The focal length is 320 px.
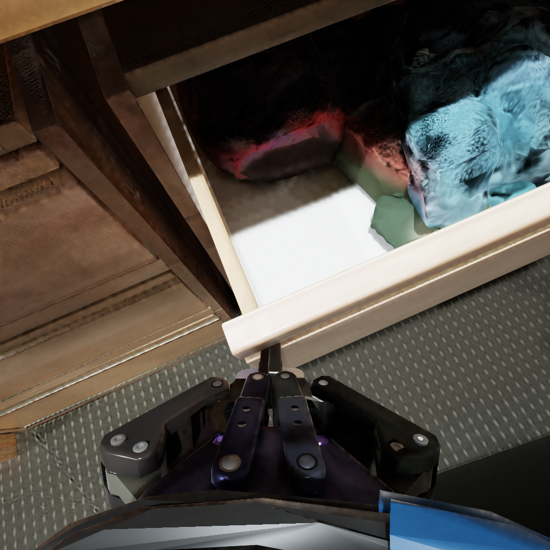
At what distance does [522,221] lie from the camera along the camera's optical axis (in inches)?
7.15

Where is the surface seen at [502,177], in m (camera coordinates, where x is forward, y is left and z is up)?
(0.340, -0.240, 0.103)

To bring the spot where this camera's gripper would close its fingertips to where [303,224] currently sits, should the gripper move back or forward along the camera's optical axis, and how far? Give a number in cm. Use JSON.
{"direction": "forward", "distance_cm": 19.7}

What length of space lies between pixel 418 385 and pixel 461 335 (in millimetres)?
182

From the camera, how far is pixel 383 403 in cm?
82.6

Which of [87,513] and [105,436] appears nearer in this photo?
[105,436]

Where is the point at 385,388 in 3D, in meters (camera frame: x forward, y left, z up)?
(0.838, -0.287, -0.295)

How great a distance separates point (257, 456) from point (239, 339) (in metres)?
0.066

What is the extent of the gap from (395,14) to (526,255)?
0.955ft

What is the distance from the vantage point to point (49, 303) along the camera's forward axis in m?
0.421

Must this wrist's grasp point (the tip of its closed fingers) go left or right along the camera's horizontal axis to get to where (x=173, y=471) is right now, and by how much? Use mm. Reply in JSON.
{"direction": "left", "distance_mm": 32}

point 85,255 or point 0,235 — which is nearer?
point 0,235

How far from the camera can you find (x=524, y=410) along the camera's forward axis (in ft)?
2.594

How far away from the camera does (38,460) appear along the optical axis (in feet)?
2.803

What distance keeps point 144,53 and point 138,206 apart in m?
0.166

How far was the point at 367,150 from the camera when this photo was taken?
340 millimetres

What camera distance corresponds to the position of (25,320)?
435 millimetres

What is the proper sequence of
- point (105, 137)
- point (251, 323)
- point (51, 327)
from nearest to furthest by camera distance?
point (251, 323), point (105, 137), point (51, 327)

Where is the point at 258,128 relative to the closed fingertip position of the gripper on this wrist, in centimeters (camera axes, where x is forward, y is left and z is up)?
(12.9, 1.5, 20.6)

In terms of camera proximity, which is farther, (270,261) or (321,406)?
(270,261)

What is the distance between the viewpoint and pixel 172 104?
0.295 metres

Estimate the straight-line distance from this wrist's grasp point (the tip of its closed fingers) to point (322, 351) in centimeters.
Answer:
13.2

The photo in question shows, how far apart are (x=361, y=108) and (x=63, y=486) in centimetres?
107.7

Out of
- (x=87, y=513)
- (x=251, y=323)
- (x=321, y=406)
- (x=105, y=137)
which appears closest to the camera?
(x=321, y=406)

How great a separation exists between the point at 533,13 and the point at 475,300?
71.7 centimetres

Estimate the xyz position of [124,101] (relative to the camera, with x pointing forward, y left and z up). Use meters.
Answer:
(0.243, 0.113, 0.131)

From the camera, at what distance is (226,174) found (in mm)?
441
